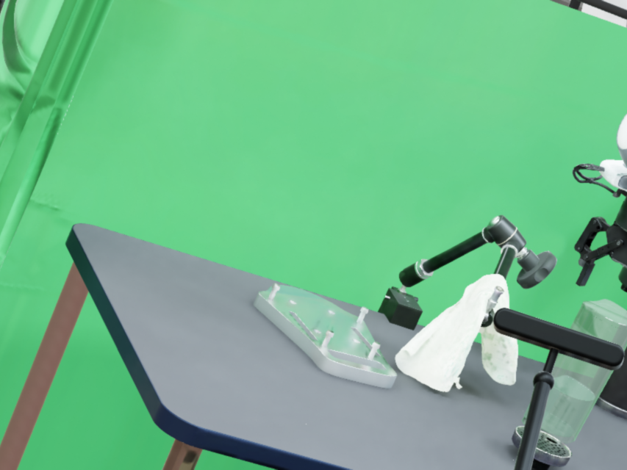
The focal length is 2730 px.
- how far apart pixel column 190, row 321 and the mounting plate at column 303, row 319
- approximately 0.22 m
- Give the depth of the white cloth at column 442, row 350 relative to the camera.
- approximately 4.07 m
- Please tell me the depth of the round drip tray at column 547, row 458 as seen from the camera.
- approximately 3.93 m
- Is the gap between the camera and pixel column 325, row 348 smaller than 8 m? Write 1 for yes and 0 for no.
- 1
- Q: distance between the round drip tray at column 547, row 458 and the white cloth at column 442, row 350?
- approximately 0.25 m
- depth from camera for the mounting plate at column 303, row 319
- approximately 4.08 m
